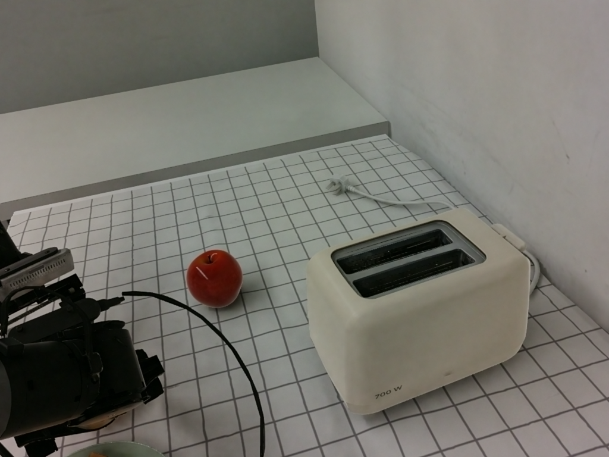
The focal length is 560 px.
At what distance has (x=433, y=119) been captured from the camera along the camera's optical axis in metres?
1.060

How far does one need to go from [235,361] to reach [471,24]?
608mm

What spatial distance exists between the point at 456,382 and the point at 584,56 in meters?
0.402

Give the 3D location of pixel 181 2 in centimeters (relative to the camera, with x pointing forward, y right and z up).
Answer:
(157.9, -34.6, 63.8)

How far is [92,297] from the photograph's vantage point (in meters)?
0.857

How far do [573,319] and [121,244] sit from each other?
718 millimetres

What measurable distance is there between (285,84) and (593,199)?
1037 millimetres

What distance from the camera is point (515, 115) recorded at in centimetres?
79.8

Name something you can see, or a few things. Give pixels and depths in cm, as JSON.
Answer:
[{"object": "white power cord", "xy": [341, 180], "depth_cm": 102.8}, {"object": "red apple", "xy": [210, 278], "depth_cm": 76.2}]

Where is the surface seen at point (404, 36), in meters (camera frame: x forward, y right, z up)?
(1.106, 0.197, 0.380)

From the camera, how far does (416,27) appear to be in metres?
1.045

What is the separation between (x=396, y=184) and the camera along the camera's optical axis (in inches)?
41.40

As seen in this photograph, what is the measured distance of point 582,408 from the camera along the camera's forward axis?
1.985 feet

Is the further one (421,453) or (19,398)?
(421,453)

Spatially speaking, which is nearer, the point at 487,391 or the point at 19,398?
the point at 19,398

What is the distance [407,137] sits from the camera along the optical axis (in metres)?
1.209

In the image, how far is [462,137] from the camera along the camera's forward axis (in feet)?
3.171

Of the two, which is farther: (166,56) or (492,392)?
(166,56)
